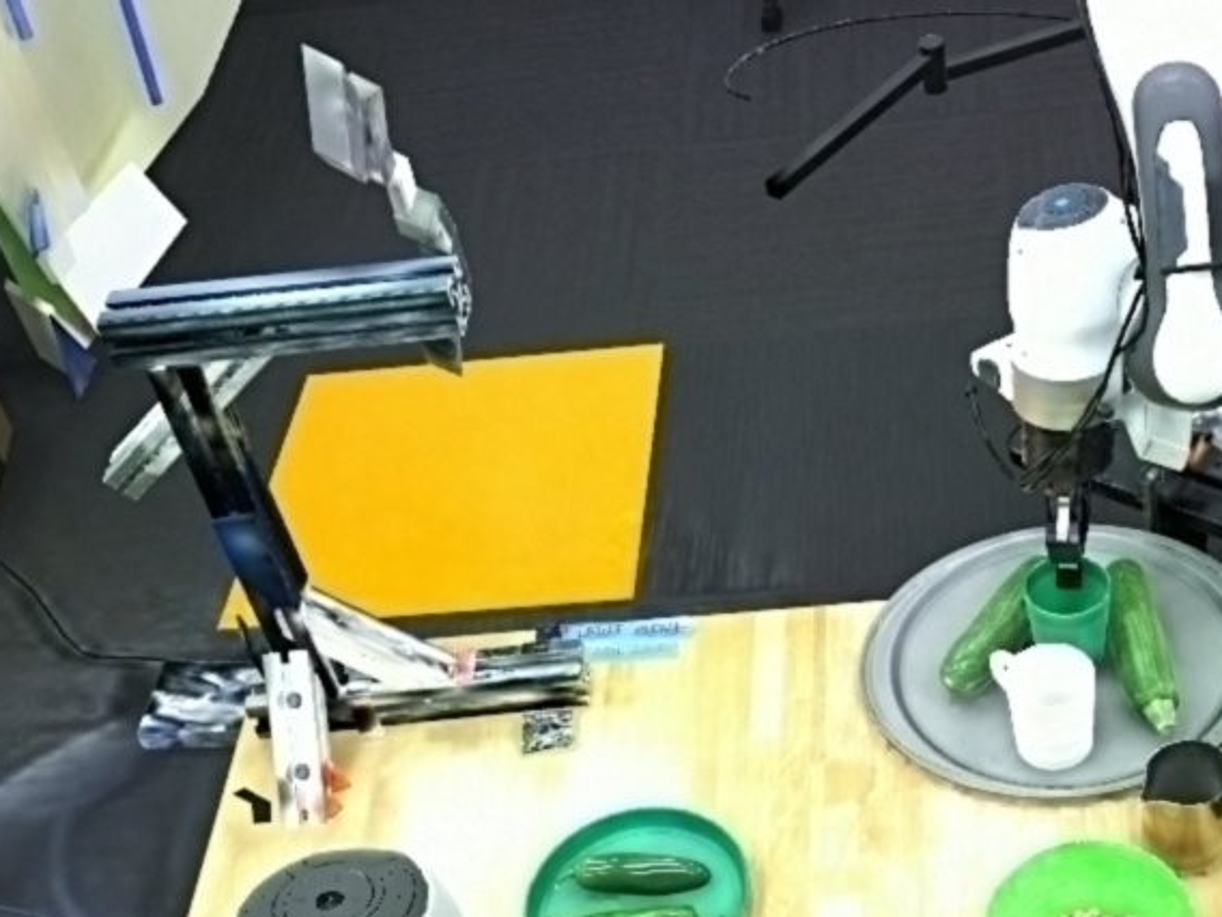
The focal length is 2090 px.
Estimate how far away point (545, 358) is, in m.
3.488
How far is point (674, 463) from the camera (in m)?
3.265
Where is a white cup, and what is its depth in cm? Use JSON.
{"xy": [1046, 676], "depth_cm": 176.0}
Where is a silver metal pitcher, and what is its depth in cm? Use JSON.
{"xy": [1171, 806], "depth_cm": 160.8}
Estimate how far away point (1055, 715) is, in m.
1.695
